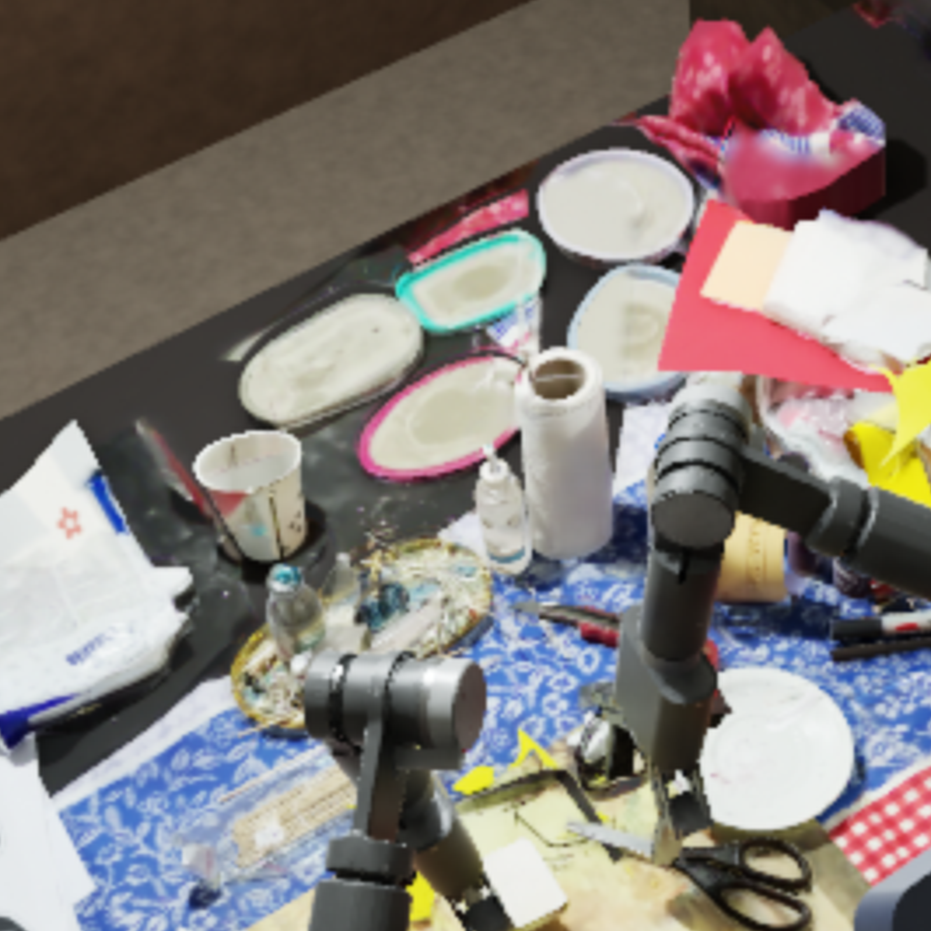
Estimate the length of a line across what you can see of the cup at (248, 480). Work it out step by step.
True size ≈ 11.4 cm
Opposite edges: (246, 434), (254, 559)
Size in the image = √((254 - 246)² + (559 - 434)²) = 125 px
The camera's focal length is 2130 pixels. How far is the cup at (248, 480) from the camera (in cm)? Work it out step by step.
Distance = focal length × true size / size in the image = 2130 × 11.4 / 125 = 194.3 cm
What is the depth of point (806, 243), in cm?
194.6
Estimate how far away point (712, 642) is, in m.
1.80
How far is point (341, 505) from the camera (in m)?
1.94
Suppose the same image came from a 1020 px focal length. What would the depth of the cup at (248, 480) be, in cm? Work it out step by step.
Distance = focal length × true size / size in the image = 1020 × 11.4 / 125 = 93.0 cm
